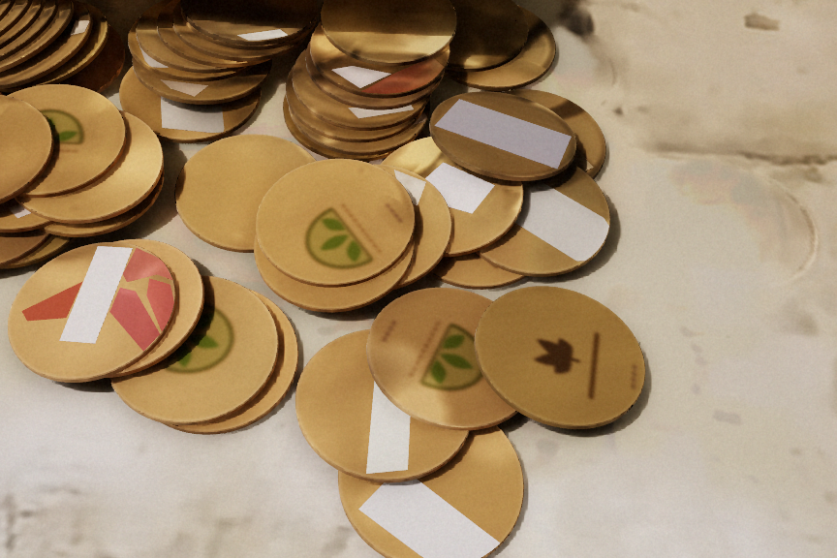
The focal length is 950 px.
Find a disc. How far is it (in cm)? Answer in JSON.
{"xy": [520, 352], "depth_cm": 30.7}
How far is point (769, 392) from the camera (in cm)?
30.8
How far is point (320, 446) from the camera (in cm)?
28.6
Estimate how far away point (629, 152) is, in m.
0.37
